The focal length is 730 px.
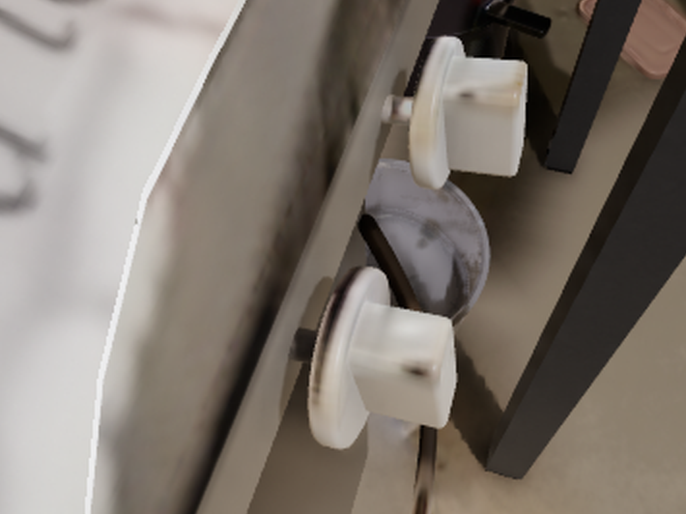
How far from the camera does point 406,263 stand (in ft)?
3.368

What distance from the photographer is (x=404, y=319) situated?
0.137m

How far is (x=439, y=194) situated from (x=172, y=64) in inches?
36.39

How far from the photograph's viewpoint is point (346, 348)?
134 mm

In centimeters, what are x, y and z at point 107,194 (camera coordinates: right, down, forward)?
(-2.0, -0.5, 6.2)

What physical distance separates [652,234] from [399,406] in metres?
0.307

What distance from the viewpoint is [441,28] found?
0.989 metres

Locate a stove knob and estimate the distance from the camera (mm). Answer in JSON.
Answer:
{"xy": [445, 134], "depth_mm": 178}

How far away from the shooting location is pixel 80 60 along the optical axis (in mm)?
65

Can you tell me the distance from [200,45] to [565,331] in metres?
0.497

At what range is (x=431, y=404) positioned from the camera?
5.60 inches

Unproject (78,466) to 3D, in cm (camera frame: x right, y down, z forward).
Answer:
(-2.0, 1.6, 5.6)

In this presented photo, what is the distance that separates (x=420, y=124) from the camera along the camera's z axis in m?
0.165

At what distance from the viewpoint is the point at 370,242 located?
28.9 cm
